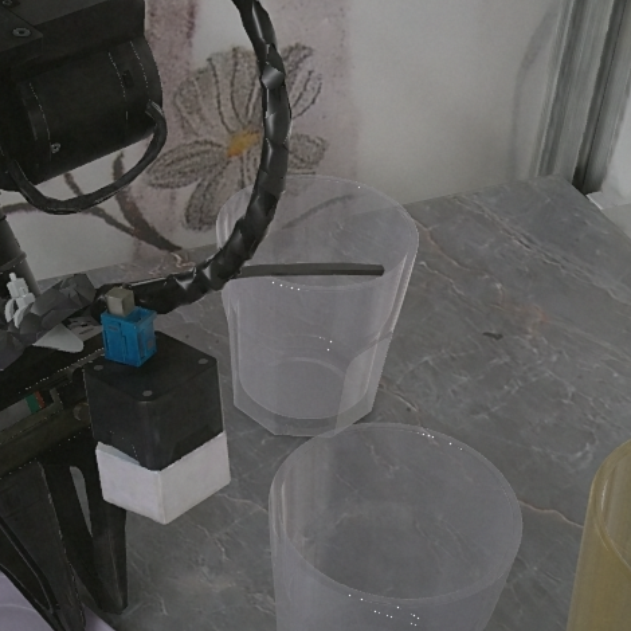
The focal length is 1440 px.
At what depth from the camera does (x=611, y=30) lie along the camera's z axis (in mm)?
795

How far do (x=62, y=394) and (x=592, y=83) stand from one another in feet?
1.344

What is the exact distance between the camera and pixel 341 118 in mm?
788

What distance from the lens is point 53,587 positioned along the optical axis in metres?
0.500

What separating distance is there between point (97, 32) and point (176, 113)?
0.768ft

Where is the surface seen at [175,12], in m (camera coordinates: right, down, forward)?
(-0.068, -0.147, 0.707)

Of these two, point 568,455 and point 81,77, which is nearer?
point 81,77

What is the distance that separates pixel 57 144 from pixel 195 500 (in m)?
0.143

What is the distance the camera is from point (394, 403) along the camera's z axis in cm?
65.5

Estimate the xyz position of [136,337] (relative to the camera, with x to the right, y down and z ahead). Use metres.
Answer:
(-0.052, 0.006, 0.419)

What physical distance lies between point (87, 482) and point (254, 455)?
5.05 inches

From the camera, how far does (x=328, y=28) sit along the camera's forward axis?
0.750 meters

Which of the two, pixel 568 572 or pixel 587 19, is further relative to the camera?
pixel 587 19

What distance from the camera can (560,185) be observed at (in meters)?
0.810

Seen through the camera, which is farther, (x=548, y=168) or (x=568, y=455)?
(x=548, y=168)

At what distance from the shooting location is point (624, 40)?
0.792 meters

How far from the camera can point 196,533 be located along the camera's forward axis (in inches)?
22.96

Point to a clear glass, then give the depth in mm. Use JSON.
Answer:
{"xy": [377, 602], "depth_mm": 445}
